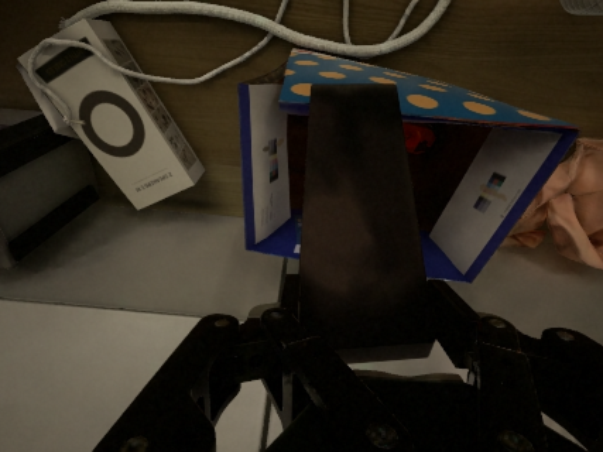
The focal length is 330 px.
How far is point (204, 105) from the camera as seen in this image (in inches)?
19.20

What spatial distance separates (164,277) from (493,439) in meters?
0.449

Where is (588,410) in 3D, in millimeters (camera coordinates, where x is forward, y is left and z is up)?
(106, -89, -57)

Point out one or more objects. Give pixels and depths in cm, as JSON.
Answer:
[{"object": "thin white rope", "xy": [33, 60], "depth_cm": 40.4}, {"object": "black bar", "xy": [379, 262], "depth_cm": 16.5}, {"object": "white product box", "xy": [109, 106], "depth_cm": 43.4}, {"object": "thick white rope", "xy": [100, 7], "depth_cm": 41.4}]

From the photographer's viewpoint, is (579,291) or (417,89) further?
(579,291)

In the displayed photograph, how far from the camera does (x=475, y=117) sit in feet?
0.872

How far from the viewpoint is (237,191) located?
563mm

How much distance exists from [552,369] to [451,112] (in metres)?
0.214

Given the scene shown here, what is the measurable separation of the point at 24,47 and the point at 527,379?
64.3 centimetres

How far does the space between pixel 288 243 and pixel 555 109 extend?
428 millimetres

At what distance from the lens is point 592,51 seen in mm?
436

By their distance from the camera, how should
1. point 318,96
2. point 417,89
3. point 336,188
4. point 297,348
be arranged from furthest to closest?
1. point 417,89
2. point 318,96
3. point 336,188
4. point 297,348

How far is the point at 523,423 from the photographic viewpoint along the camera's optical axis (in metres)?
0.071

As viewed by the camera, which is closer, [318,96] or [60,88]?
[318,96]

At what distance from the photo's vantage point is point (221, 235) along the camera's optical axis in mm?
545

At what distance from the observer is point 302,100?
0.258 meters

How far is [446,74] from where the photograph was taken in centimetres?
45.5

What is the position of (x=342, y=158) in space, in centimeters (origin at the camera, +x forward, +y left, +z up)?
(18.6, -2.2, 3.7)
